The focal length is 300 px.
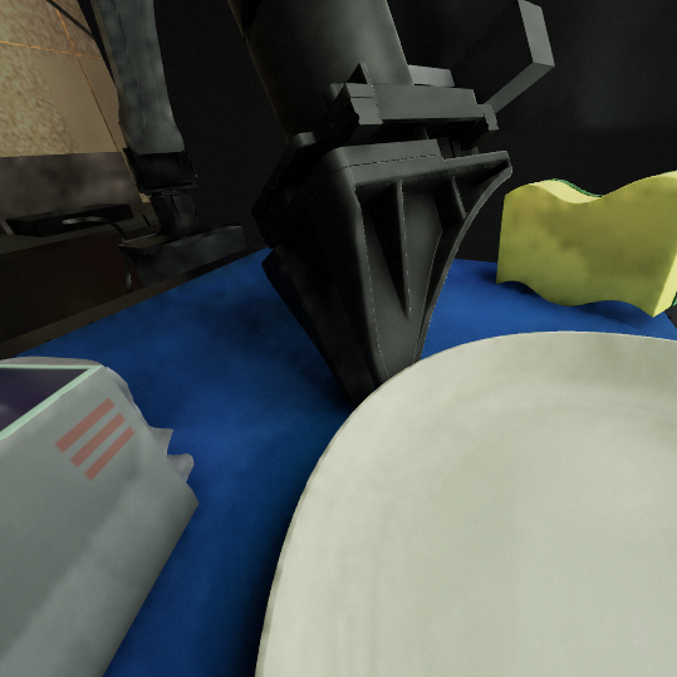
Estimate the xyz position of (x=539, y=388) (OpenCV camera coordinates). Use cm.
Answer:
(8.9, 2.3, 12.5)

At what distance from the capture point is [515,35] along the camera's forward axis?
0.142m

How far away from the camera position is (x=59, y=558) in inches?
2.46

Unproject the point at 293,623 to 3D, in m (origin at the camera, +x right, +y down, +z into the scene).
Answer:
(-0.009, 0.058, 0.056)

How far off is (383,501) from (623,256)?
0.194m

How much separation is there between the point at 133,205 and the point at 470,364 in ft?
4.180

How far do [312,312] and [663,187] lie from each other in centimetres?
18.4

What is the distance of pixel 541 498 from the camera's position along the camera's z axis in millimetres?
88

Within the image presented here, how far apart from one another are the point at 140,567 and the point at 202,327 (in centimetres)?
16.8

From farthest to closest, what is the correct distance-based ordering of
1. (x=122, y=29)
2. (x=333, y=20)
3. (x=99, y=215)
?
(x=99, y=215) → (x=122, y=29) → (x=333, y=20)

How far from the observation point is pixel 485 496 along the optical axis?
91mm

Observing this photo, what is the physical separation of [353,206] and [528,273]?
0.187 m

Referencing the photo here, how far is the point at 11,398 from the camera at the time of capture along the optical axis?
66 millimetres

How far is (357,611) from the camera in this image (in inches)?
2.62

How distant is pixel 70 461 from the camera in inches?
2.60

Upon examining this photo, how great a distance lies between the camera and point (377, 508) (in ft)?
0.288

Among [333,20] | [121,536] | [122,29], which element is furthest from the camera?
[122,29]

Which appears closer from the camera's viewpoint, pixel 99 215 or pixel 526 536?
pixel 526 536

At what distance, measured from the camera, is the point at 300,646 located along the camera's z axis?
0.179ft

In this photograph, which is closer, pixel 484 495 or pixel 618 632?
pixel 618 632

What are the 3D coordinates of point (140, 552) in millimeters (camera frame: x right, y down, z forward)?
(-54, 60, 81)

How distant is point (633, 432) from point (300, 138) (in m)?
0.157

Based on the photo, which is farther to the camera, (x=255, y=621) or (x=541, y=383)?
(x=541, y=383)
